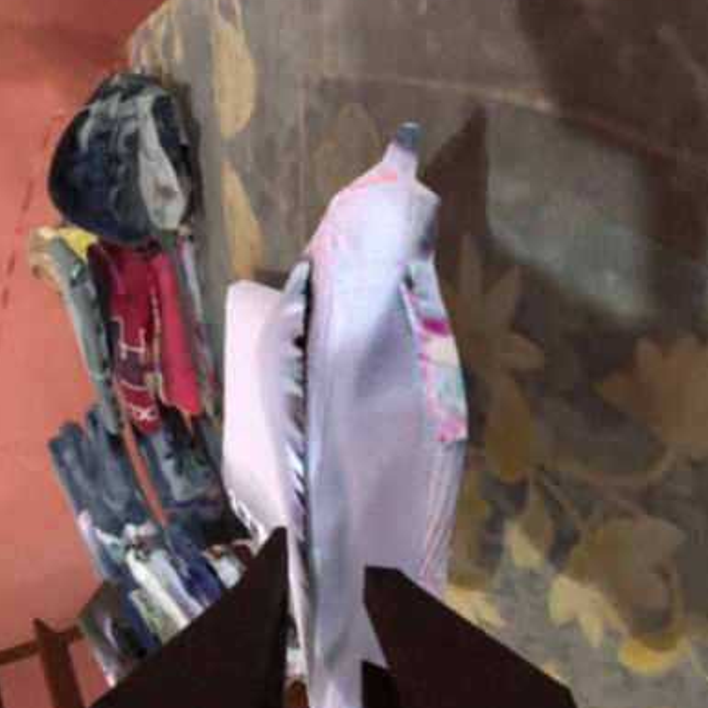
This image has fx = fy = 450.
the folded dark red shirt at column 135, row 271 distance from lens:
36 centimeters
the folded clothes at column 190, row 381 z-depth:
43 centimeters
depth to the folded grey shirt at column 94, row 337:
37 centimeters
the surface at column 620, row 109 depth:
7 centimeters
